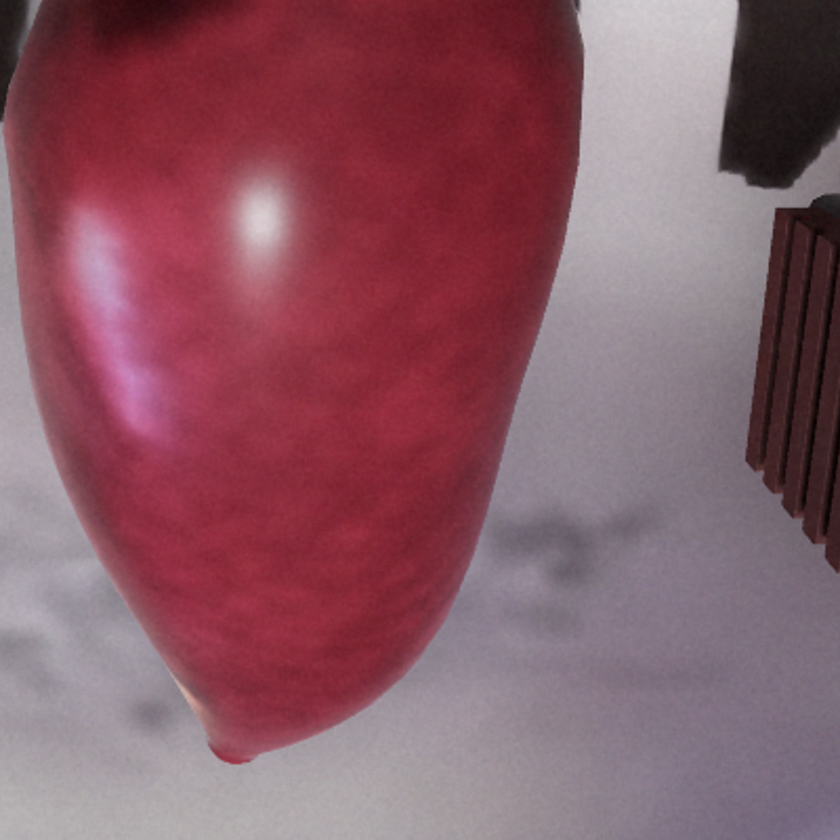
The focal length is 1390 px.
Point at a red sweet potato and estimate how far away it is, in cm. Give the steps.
Location: (246, 473)
Edge pixels: (32, 382), (522, 382)
Size in the image = 522 - 32 = 490 px
True size ≈ 3.8 cm
Depth = focal length × true size / size in the image = 1390 × 3.8 / 490 = 10.8 cm
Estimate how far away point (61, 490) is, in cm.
15.7
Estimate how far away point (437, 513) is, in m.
0.112
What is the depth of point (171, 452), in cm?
10.2
